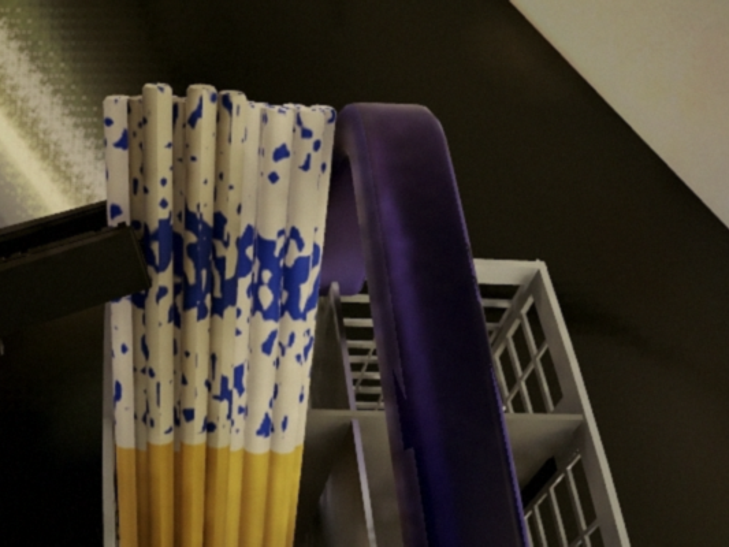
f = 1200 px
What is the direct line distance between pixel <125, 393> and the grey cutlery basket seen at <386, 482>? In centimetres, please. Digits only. 9.7
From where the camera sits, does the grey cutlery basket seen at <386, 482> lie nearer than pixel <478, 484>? nope
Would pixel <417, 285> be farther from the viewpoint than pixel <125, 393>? nope
